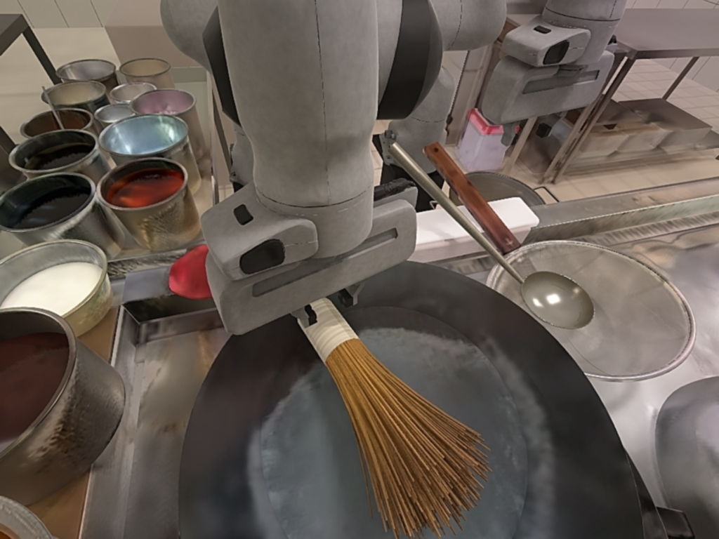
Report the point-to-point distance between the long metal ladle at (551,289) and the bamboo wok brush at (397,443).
approximately 0.511 metres
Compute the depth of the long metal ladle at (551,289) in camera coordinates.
approximately 0.651 metres
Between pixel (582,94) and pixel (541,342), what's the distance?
approximately 0.373 metres
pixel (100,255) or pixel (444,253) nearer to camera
pixel (100,255)
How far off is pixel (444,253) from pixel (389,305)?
approximately 0.253 metres
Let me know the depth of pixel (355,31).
approximately 0.158 metres
